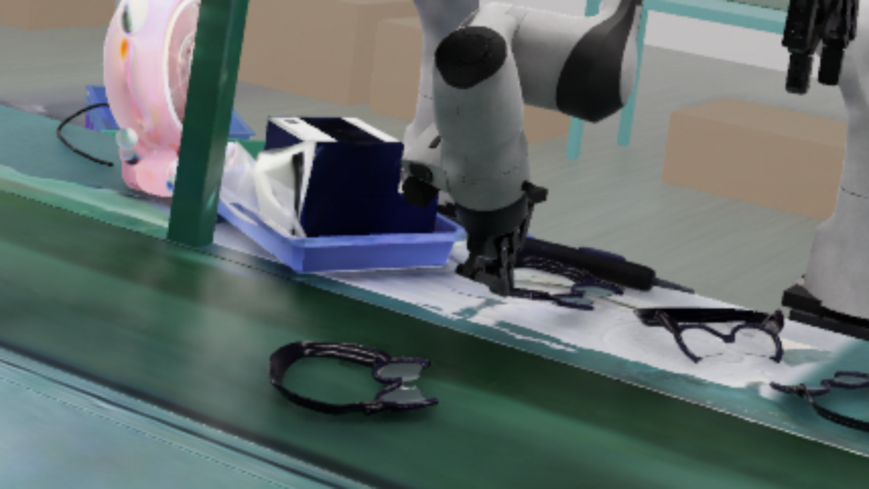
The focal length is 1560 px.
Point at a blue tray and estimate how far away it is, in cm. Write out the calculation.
Position in the image: (295, 248)
Edges: (249, 235), (452, 248)
Span in pixels = sqrt((452 - 249)^2 + (248 - 235)^2) = 203 px
Physical span: about 24.2 cm
Depth = focal length * physical span / span in pixels = 1560 * 24.2 / 203 = 186.0 cm
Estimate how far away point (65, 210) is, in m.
1.918
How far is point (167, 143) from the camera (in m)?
2.024
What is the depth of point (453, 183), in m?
1.558
